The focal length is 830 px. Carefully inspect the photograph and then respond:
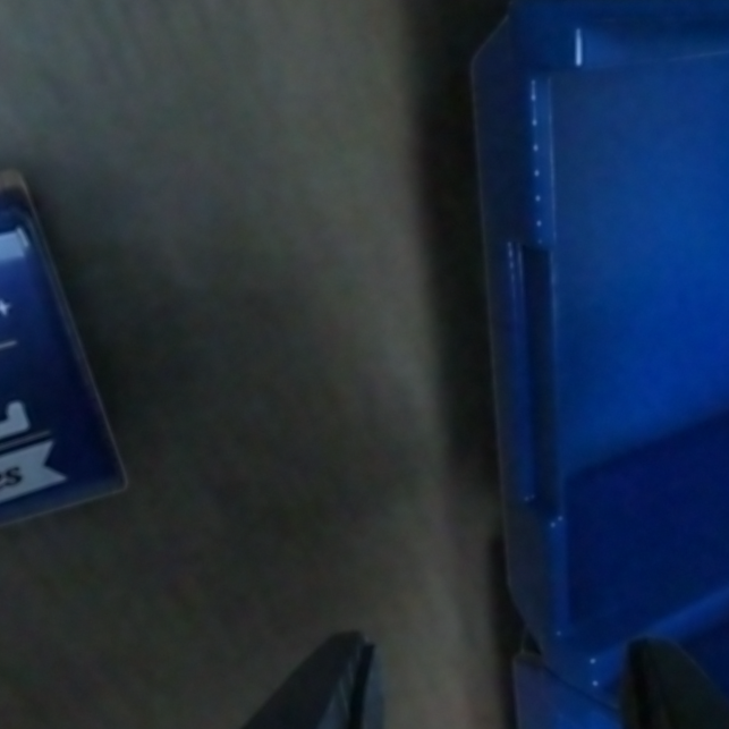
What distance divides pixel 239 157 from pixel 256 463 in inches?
1.95

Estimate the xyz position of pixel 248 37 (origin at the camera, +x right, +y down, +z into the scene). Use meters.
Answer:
(-0.015, -0.046, 0.119)

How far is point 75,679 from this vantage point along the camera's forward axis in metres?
0.143

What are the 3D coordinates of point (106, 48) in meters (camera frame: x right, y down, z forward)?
(-0.033, -0.041, 0.113)

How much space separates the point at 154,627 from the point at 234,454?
1.26 inches

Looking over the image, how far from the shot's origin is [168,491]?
138mm

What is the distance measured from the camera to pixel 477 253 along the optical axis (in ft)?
0.473

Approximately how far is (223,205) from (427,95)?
3.7 cm

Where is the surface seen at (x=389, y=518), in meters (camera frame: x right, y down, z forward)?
(0.005, 0.029, 0.156)

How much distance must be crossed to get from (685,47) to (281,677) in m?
0.127

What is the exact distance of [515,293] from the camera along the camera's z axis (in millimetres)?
110

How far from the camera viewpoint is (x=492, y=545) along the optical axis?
0.553 feet

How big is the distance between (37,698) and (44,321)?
0.238 feet

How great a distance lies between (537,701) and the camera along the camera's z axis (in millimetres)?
138

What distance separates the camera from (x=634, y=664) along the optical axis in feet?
0.284

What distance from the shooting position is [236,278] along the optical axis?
130 millimetres

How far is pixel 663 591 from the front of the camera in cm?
13.0
